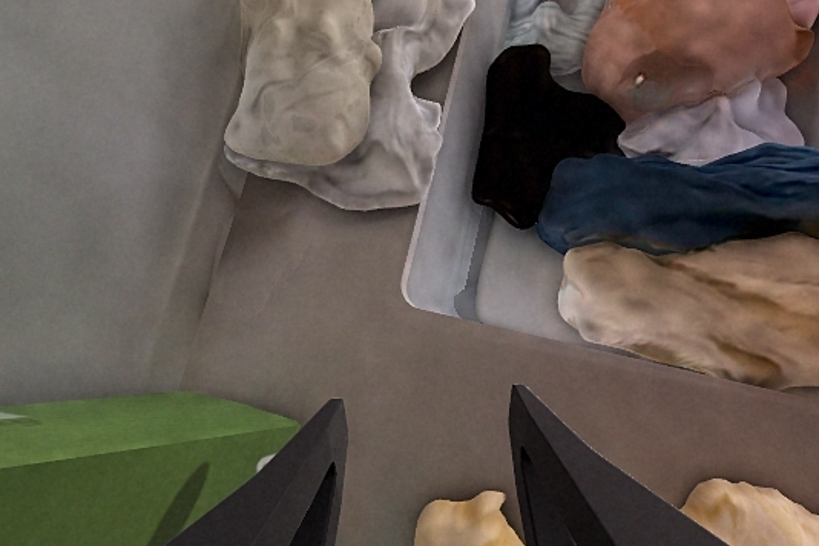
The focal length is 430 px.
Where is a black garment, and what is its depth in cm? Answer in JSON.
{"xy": [522, 149], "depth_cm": 39.8}
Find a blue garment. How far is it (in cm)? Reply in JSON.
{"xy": [772, 174], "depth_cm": 26.8}
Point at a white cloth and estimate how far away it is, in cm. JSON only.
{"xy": [401, 164], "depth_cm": 28.9}
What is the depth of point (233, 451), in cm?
23.2
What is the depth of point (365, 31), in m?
0.29
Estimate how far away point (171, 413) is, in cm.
23.6
